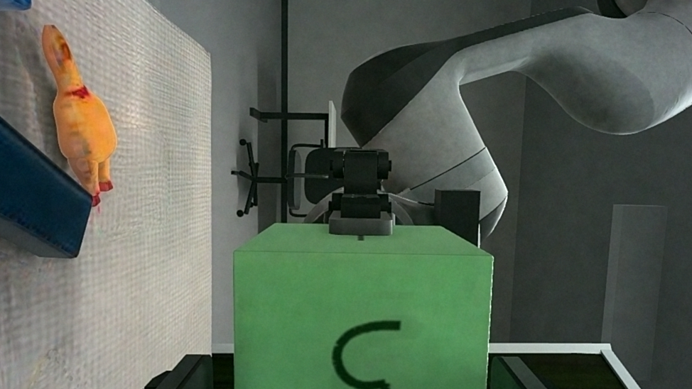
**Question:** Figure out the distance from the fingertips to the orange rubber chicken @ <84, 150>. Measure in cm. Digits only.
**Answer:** 35.3

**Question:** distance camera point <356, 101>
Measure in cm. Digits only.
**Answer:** 37.6

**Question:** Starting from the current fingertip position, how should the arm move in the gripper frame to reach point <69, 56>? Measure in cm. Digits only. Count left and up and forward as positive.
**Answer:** (22.5, 15.4, 24.5)

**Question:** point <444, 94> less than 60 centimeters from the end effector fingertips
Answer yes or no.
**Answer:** Yes

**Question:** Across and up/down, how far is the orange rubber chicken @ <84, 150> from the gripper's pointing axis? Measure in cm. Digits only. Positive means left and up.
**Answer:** (22.6, 8.1)

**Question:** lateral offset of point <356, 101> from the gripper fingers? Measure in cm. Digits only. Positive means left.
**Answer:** -0.5

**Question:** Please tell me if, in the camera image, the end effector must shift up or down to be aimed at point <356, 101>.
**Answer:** up

